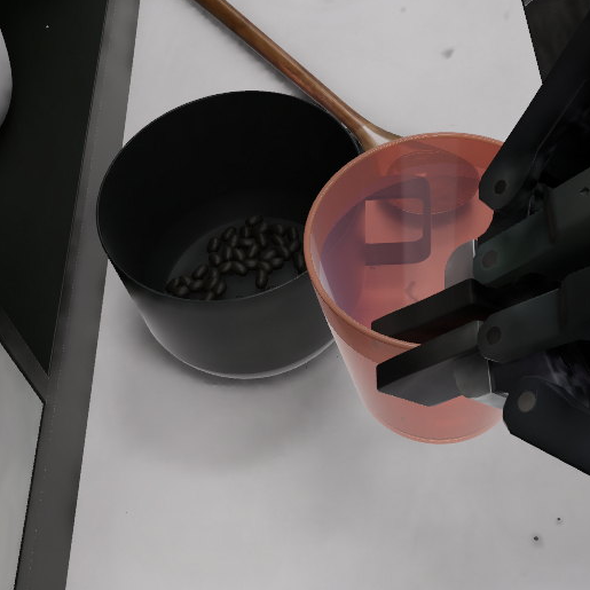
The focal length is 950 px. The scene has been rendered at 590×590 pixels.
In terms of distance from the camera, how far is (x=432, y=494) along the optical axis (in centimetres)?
44.0

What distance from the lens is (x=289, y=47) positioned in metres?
0.62

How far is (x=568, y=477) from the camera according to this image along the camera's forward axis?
0.44m

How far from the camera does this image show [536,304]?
0.22m

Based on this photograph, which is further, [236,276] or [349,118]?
[349,118]

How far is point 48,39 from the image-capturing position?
0.53 metres

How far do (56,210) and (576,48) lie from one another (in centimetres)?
29.0

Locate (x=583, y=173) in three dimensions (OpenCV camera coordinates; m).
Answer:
(0.062, -0.026, 0.215)

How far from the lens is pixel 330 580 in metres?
0.42

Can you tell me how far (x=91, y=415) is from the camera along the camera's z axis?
1.584 ft

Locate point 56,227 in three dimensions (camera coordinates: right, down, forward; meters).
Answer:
(-0.115, -0.033, 0.452)

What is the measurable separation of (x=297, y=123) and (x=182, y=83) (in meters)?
0.16

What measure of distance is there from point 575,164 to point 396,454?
232 millimetres

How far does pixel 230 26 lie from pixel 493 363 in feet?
1.46

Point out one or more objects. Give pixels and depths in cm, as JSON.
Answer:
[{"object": "wooden spoon", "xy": [363, 131], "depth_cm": 55.3}]

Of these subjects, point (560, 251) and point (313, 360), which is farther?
point (313, 360)

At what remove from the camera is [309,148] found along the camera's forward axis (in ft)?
1.60

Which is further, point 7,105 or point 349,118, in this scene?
point 349,118
